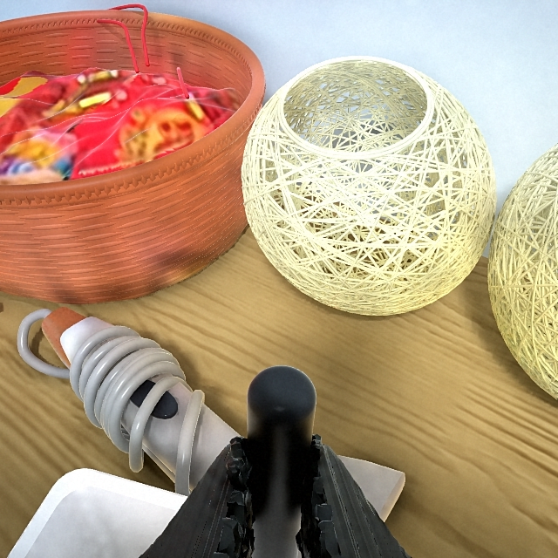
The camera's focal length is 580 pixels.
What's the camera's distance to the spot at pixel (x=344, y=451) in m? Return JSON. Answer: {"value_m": 0.265}
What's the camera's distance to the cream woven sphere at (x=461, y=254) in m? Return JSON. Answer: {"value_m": 0.272}
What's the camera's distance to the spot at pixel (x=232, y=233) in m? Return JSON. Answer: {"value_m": 0.370}
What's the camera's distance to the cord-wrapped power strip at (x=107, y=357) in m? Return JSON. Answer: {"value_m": 0.252}
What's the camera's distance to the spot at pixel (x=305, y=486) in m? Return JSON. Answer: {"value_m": 0.087}
